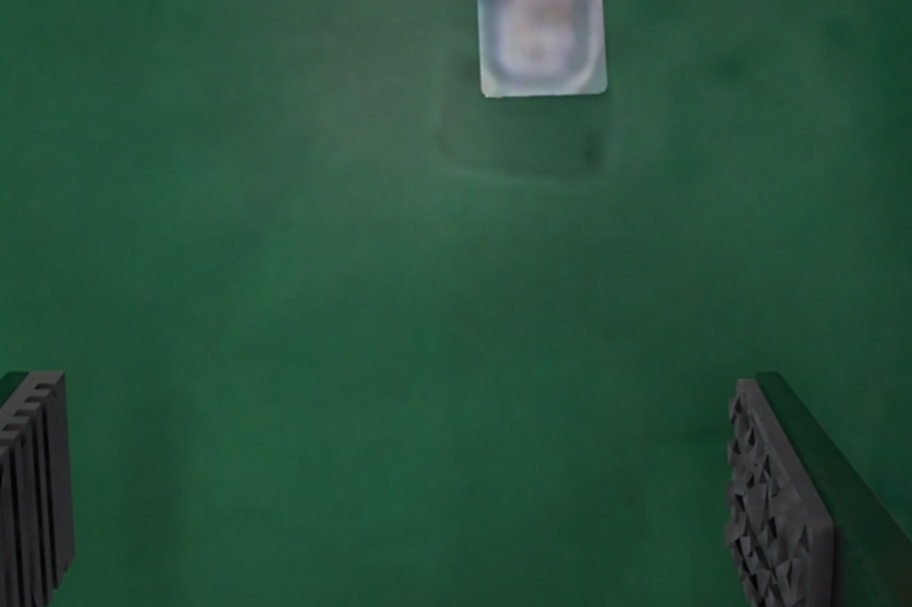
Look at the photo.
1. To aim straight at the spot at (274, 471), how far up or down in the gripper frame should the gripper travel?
3.5 cm down
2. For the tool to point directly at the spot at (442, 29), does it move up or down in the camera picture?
up
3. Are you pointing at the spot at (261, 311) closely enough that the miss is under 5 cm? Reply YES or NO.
YES
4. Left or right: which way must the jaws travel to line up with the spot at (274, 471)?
left
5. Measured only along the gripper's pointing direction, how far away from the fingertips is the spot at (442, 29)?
about 9.1 cm
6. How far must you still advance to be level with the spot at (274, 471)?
about 7.6 cm
